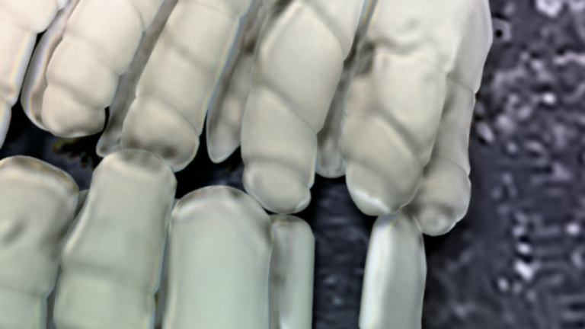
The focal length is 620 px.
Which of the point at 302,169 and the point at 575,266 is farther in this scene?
the point at 575,266

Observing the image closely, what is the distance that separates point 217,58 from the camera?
0.163m

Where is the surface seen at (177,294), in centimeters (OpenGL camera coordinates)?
(-2.5, -2.9, -13.7)

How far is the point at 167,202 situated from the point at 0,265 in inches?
1.52

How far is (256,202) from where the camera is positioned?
14.9 cm

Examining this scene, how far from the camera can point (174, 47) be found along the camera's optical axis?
0.522 feet

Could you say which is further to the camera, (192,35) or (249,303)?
(192,35)

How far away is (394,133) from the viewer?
0.493 ft

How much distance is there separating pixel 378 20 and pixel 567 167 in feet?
0.245

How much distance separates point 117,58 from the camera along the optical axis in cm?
16.2

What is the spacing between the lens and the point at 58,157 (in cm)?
18.2

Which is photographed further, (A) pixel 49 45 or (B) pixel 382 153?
(A) pixel 49 45

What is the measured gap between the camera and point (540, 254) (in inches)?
6.94

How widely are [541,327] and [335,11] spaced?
0.102 m

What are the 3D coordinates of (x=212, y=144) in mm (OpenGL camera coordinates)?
(-22, 6, -172)

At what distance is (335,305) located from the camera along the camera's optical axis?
17.0cm

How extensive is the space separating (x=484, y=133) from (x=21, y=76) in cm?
13.4

